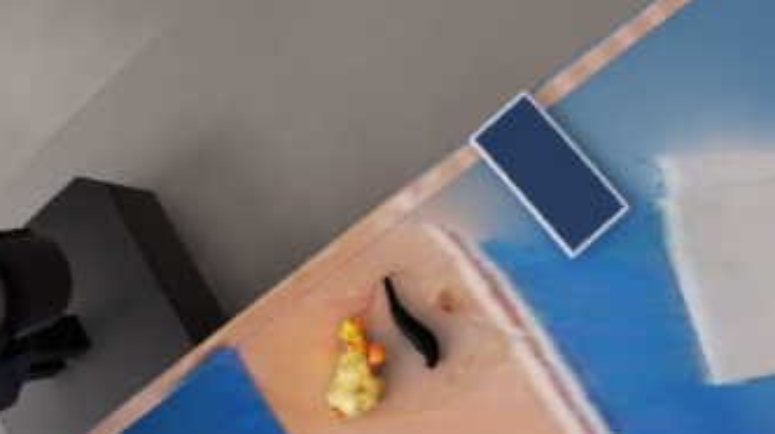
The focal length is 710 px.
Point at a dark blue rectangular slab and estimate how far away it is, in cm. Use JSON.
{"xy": [577, 211], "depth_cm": 68.6}
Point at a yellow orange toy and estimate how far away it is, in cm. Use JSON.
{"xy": [355, 381], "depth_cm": 69.7}
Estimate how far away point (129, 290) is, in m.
1.42
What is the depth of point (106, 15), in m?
1.78
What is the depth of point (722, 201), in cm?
66.8
